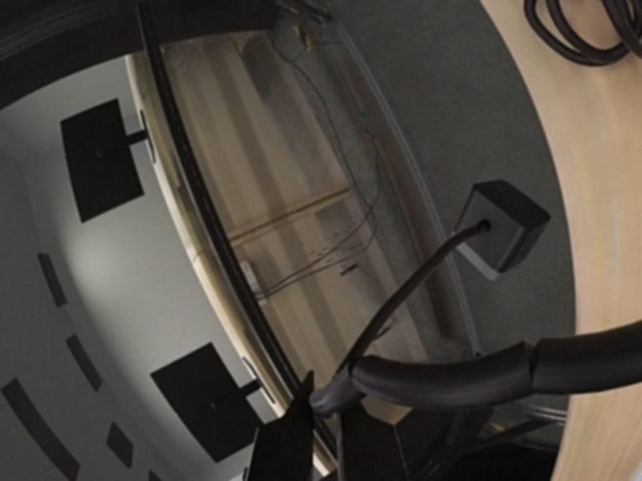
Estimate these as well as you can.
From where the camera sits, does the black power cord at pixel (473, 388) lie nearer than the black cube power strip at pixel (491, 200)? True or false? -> true
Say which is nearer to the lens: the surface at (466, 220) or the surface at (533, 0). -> surface at (533, 0)
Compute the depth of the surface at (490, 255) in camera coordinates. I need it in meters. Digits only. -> 0.193
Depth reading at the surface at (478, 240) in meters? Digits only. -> 0.201
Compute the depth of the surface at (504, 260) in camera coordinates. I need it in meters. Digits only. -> 0.183
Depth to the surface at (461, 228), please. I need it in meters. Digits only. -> 0.214
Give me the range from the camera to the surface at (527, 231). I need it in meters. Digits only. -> 0.163
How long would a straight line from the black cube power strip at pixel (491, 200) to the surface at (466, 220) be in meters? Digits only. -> 0.030
